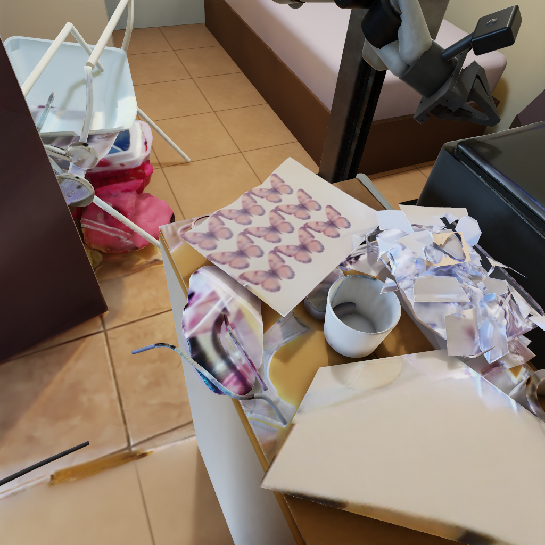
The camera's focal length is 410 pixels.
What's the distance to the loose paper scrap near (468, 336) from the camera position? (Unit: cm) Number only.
40.4
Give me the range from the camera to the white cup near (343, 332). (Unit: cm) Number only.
39.7
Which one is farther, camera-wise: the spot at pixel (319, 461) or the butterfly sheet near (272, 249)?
butterfly sheet near (272, 249)
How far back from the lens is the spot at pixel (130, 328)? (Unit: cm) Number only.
141.3
